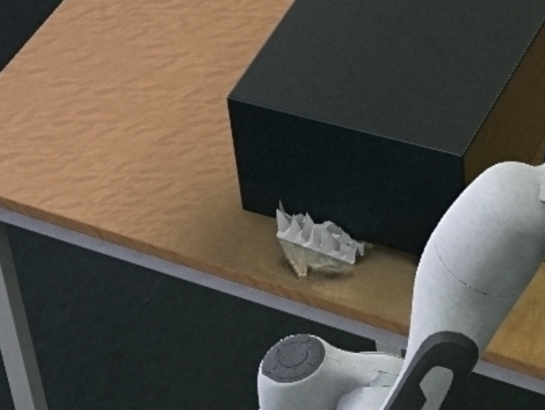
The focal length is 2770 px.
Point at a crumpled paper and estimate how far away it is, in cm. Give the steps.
Pixel: (300, 231)
Edges: (276, 218), (363, 252)
Size in the image = √((363 − 276)² + (252 − 218)²) = 93 px
Actual size ≈ 12.7 cm
Distance from the camera = focal length × actual size / size in the image = 2770 × 12.7 / 93 = 378.3 cm
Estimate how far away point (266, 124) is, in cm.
355.2
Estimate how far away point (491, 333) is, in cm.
281.5
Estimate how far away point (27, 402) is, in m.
4.12
